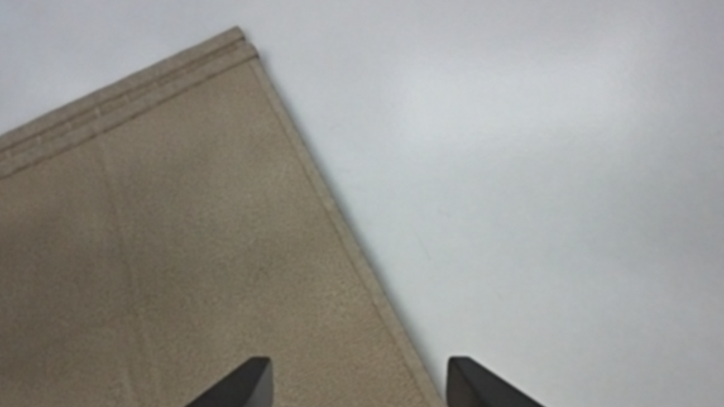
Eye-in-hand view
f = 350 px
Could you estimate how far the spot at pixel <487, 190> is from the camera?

The camera is 269 millimeters from the spot at pixel <487, 190>.

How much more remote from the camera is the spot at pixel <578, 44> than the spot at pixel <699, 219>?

That's about 60 millimeters.

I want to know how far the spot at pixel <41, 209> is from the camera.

About 278 millimeters.

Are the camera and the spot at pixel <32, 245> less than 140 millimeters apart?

No.

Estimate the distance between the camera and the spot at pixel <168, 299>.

Close to 245 millimeters.

